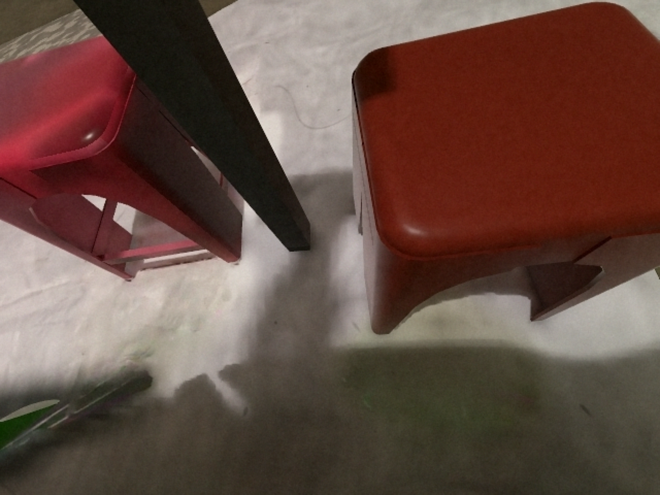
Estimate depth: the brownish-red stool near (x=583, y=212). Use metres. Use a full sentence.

The camera sees the brownish-red stool near (x=583, y=212) at a depth of 0.136 m.

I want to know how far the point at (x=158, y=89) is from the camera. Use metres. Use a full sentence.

The z-distance from the camera to the point at (x=158, y=89) is 0.163 m.

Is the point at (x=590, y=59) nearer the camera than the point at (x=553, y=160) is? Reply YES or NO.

NO.

